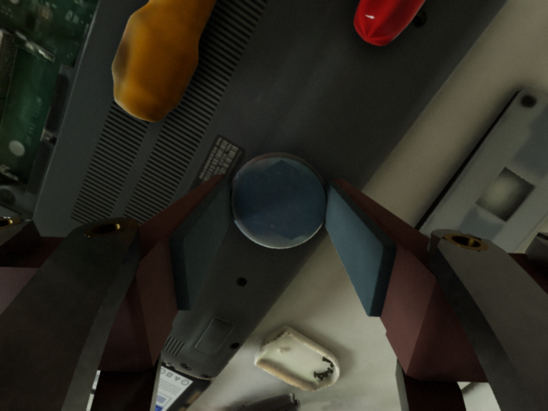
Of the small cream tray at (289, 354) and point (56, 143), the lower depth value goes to point (56, 143).
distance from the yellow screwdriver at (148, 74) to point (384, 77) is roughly 98 mm
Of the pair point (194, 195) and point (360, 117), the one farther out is point (360, 117).
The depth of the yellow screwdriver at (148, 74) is 84 mm.
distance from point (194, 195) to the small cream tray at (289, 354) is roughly 176 mm
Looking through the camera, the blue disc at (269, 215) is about 103 mm away.
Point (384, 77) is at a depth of 106 mm.
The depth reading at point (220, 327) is 153 mm.
